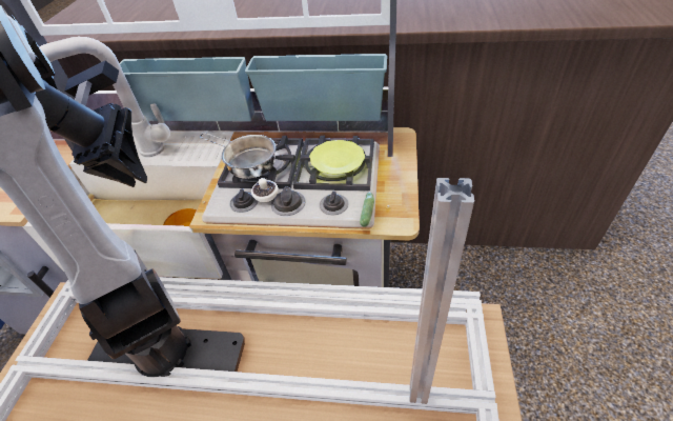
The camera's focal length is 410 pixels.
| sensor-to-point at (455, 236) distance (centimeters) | 25.4 |
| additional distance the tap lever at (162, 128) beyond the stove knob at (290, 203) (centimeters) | 12.9 |
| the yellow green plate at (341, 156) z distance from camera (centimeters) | 75.0 |
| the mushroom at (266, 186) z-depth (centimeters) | 70.5 |
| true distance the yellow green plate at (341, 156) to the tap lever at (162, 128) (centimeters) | 36.5 |
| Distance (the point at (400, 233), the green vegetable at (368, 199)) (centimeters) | 7.4 |
